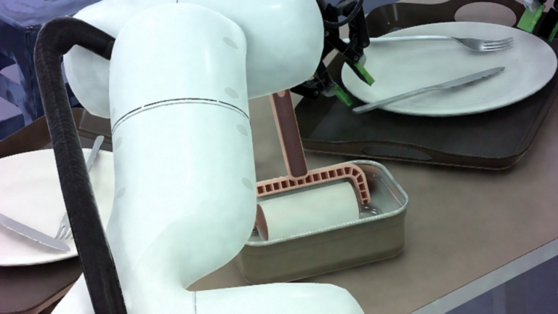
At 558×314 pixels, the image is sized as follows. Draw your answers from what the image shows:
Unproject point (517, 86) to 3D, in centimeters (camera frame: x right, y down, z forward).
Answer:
(28.2, -8.4, 225.8)

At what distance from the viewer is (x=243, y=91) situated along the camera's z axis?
4.958 ft

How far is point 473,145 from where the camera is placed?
215.3 cm

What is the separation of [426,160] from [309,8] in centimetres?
55.1

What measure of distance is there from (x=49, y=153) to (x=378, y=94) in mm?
396

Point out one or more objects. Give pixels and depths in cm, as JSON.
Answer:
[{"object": "silver knife", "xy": [17, 224], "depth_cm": 204.8}, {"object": "silver fork", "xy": [471, 43], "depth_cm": 235.8}, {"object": "lint roller", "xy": [330, 205], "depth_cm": 198.8}]

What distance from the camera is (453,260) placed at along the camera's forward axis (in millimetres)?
1940

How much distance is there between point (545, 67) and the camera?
89.61 inches

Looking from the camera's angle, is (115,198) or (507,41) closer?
(115,198)

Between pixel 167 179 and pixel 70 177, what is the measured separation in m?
0.072

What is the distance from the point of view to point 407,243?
1.980 meters

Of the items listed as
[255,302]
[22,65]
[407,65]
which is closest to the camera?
[255,302]

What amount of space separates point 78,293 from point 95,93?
248mm

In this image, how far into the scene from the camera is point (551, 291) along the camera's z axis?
355.1 centimetres

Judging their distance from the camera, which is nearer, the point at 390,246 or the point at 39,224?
the point at 390,246

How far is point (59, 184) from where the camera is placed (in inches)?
84.72

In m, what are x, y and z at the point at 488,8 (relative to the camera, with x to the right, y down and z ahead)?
(0.274, -0.194, 2.498)

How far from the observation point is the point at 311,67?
161.1 centimetres
